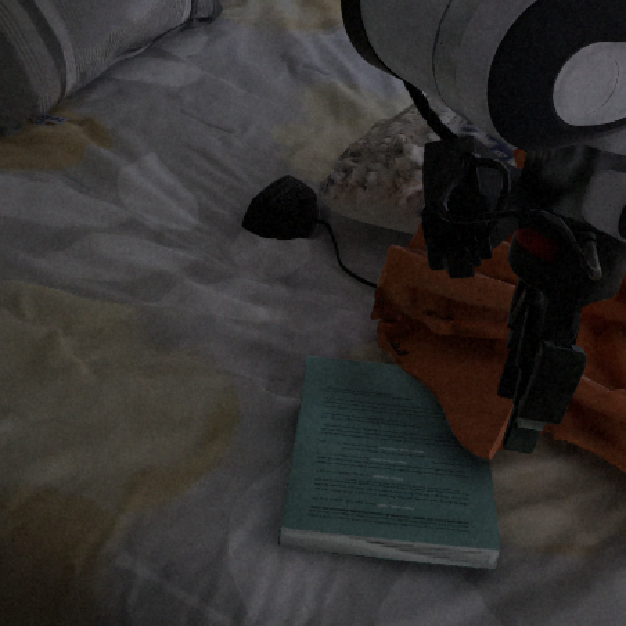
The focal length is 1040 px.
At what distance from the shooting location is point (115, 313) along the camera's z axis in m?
0.955

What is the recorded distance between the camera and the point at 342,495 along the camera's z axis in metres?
0.787

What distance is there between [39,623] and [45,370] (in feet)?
0.712

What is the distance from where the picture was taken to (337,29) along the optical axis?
1.790 metres

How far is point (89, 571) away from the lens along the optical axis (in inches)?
29.02

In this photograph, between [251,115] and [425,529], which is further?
[251,115]

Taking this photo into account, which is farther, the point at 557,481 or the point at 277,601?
the point at 557,481

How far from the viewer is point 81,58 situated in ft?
4.559

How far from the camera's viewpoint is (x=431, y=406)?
35.32 inches

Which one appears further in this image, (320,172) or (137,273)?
(320,172)

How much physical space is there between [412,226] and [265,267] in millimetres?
175

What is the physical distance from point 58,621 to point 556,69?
20.21 inches

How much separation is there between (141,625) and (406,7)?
0.445m

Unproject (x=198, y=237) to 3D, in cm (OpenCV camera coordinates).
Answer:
(-12.3, -8.2, 112.7)

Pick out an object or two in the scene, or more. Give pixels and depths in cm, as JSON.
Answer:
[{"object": "teal book", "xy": [378, 452], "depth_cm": 83.6}, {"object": "black alarm clock", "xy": [274, 205], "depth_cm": 117.2}]

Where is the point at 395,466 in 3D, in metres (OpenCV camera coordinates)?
(0.066, 0.122, 0.822)

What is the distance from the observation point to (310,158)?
53.51 inches

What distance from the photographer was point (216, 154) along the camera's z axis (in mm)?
1325
